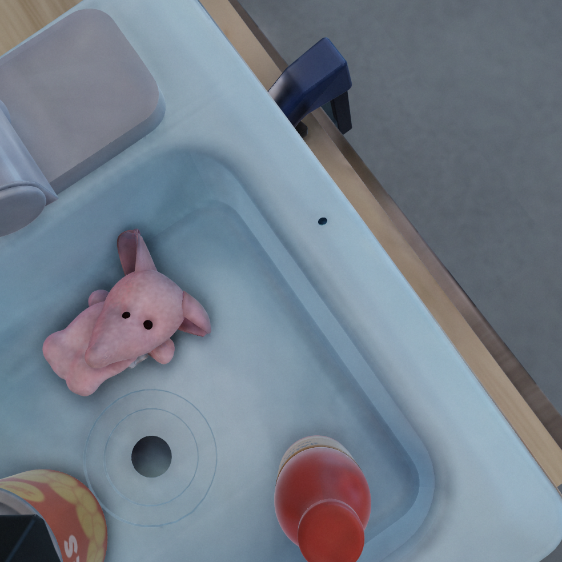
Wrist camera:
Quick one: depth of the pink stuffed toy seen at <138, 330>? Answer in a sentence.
Along the camera's viewing axis, the pink stuffed toy seen at <138, 330> is 242 mm out.

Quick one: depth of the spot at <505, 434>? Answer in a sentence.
Along the camera's viewing axis, the spot at <505, 434> is 205 mm out.

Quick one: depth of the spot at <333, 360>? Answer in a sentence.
Along the camera's viewing axis, the spot at <333, 360> is 264 mm out.

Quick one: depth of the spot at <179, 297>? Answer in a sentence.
Along the camera's viewing axis, the spot at <179, 297> is 254 mm out.

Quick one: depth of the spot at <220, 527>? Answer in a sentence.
Along the camera's viewing axis, the spot at <220, 527> is 258 mm out.

